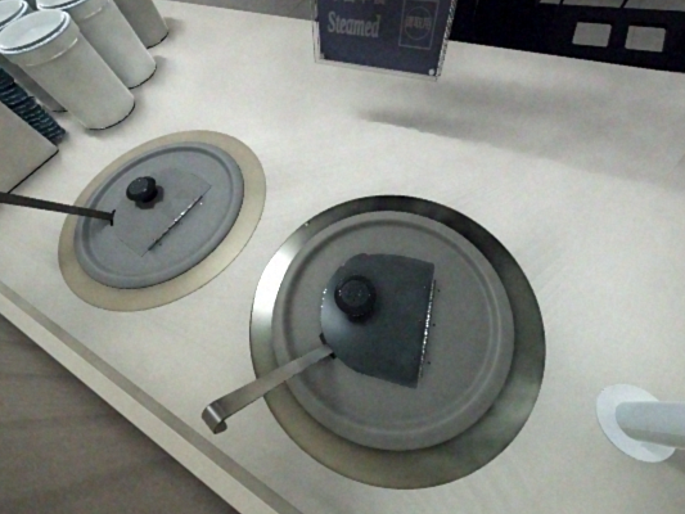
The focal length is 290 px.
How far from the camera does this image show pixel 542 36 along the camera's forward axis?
53.5 centimetres

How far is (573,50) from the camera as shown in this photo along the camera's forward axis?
1.699ft

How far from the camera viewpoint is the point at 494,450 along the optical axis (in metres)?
0.25

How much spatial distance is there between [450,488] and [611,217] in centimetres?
33.2

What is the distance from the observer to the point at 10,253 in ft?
1.35

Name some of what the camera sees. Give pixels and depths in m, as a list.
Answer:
- grey lid (144, 244): 0.386 m
- sign (400, 22): 0.307 m
- white jar (98, 108): 0.478 m

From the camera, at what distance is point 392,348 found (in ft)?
0.96

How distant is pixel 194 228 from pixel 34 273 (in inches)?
9.03

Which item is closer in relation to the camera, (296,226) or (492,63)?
(296,226)

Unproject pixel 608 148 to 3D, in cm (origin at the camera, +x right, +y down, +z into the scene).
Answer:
(33.9, -13.9, 37.4)

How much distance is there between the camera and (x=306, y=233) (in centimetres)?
36.6

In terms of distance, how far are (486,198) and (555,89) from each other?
230 mm

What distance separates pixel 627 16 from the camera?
1.706ft

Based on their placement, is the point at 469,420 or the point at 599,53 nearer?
the point at 469,420

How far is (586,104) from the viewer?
408mm

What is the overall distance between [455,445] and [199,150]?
0.50 metres

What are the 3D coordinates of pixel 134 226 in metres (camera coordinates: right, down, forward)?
(-0.291, -0.042, 0.401)
